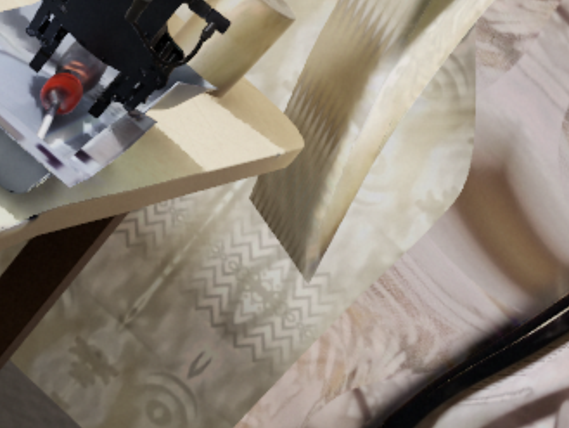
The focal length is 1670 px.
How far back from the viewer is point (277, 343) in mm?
1619

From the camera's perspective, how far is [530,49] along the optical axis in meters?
1.678

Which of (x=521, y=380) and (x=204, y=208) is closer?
(x=521, y=380)

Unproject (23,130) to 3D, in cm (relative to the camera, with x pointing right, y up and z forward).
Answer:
(-14.0, 4.4, 89.3)

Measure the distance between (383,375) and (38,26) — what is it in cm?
71.4

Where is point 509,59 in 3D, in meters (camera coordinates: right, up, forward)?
(0.228, 0.156, 1.689)

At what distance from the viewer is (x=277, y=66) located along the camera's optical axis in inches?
61.57

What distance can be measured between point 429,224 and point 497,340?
0.416ft

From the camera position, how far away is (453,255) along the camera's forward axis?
5.438ft

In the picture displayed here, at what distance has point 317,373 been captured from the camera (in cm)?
169.1

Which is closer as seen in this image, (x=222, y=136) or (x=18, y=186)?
(x=18, y=186)

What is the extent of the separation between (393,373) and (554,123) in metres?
0.293

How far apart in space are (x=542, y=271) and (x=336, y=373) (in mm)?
234

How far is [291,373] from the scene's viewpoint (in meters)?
1.720

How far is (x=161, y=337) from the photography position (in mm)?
1651

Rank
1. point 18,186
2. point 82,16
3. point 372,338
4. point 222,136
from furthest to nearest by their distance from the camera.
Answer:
point 372,338 > point 222,136 > point 82,16 > point 18,186

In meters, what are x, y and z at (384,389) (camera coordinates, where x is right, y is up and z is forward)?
(0.096, -0.168, 1.606)

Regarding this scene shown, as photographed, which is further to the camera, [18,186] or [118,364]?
[118,364]

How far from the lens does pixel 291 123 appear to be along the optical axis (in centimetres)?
142.8

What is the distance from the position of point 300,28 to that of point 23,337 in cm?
37.9

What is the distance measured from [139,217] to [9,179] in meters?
0.730

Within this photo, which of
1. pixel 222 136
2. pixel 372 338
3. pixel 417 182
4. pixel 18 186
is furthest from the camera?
pixel 372 338

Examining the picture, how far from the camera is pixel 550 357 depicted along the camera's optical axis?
144.1cm
